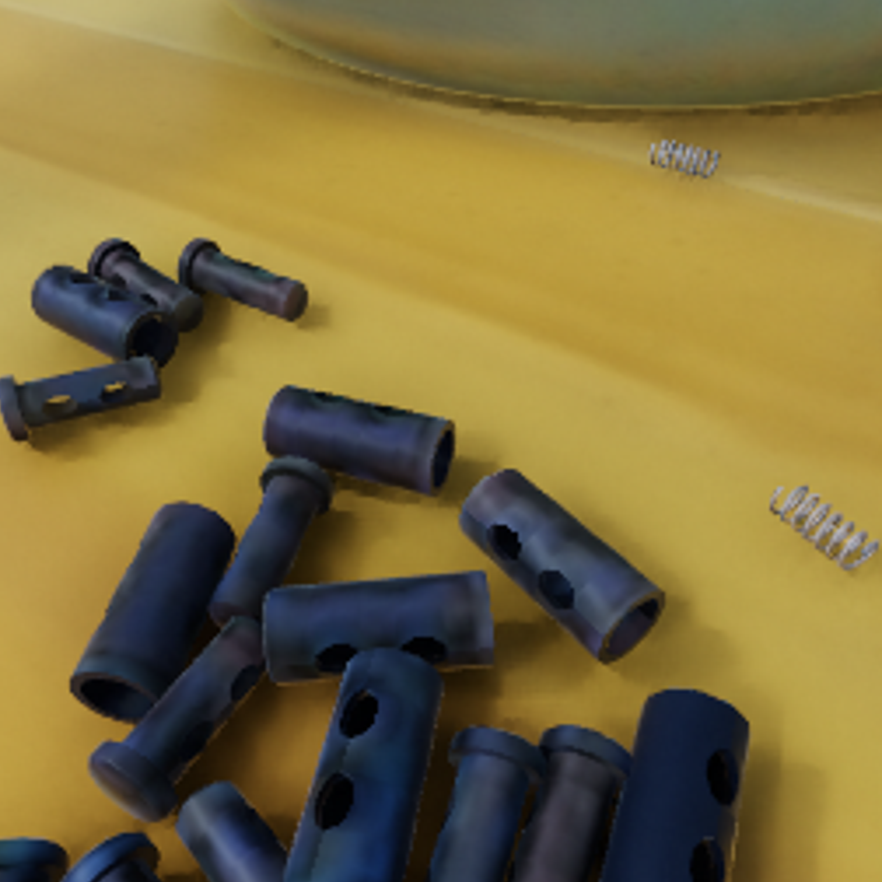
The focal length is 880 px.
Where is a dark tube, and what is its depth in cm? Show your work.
Pixel: (302, 432)
Edge pixels: (266, 415), (450, 461)
Size in pixels = sqrt((450 - 266)^2 + (461 - 415)^2) = 190 px
Actual size ≈ 1.9 cm
Distance = focal length * actual size / size in pixels = 880 * 1.9 / 190 = 8.8 cm
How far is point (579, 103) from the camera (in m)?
0.149
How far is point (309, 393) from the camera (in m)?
0.090
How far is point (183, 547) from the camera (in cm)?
7.6
